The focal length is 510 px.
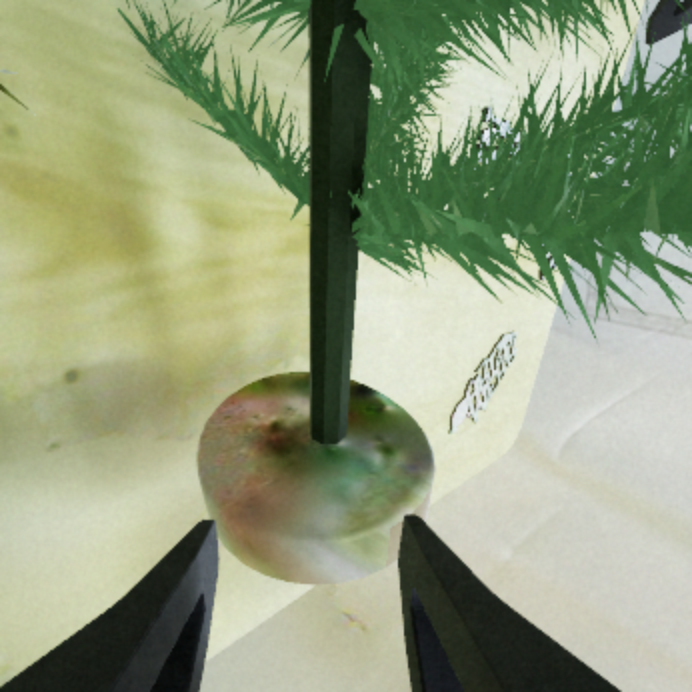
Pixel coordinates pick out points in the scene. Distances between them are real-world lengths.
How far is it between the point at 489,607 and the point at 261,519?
0.246ft

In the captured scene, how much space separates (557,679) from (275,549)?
0.286ft

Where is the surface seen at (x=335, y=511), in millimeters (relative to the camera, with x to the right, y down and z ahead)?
(-3, 45, 134)

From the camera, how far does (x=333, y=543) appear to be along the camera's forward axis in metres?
0.128

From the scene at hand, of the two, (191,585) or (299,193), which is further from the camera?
(299,193)

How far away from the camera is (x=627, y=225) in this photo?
0.073 metres

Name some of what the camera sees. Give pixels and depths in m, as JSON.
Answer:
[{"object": "small green artificial tree", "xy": [315, 479], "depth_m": 0.143}]

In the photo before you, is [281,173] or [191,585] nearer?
[191,585]

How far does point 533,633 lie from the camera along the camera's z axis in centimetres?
6.5

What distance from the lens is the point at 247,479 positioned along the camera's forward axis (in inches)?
5.61

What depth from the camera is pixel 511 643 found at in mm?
62

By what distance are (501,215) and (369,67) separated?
3.8cm

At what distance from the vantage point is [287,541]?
128 millimetres

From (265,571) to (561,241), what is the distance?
0.112 metres

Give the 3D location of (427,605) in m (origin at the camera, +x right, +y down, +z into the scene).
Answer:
(0.014, 0.045, 0.085)

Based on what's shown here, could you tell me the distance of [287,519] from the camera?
13.2cm

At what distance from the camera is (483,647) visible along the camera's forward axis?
0.061 meters
